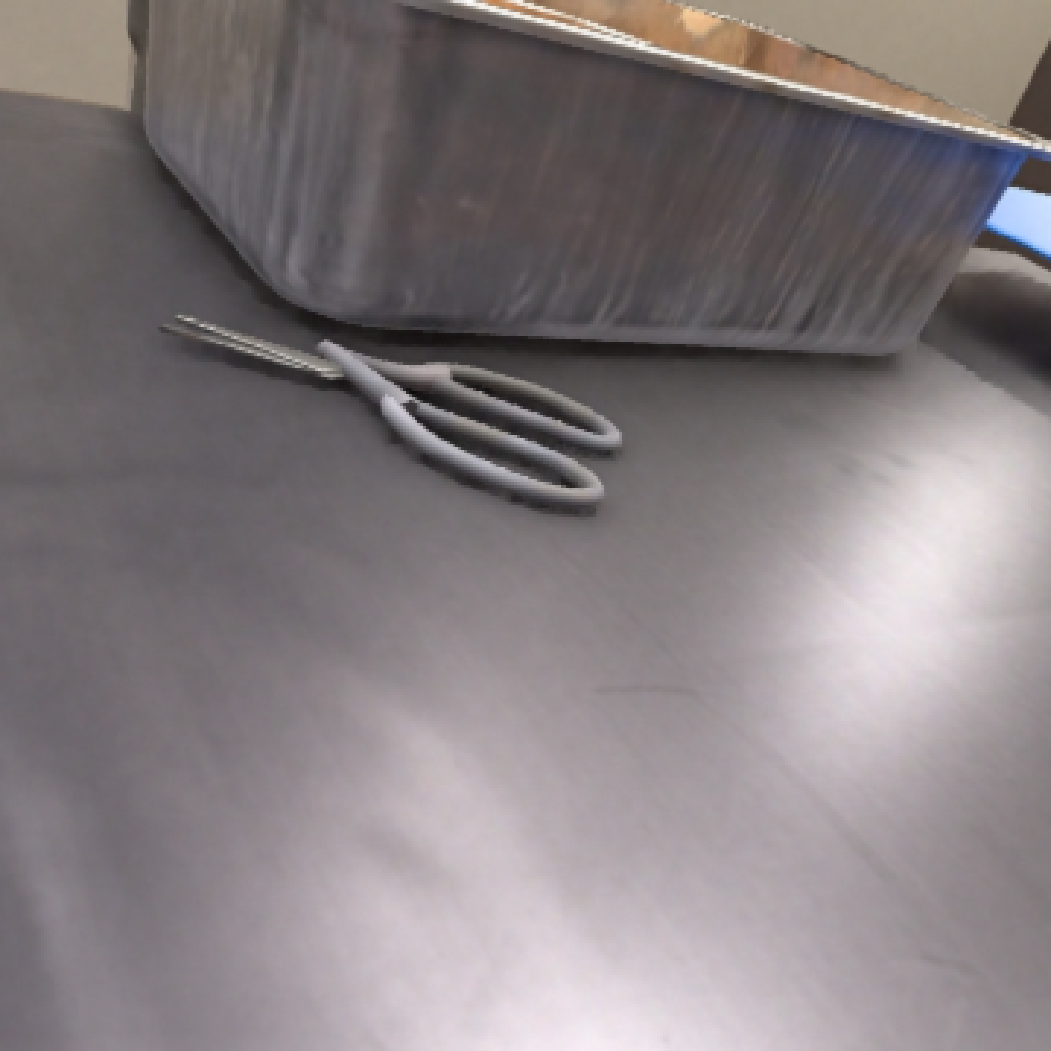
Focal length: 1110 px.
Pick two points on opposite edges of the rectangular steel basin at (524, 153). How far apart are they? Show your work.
Physical span ≈ 49.3 cm
Opposite edges: (151, 143), (1003, 191)
Span in the image = √((1003 − 151)² + (191 − 143)²) = 853 px
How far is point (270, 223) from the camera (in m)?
0.506
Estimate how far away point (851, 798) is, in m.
0.335
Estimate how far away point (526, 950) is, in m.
0.254
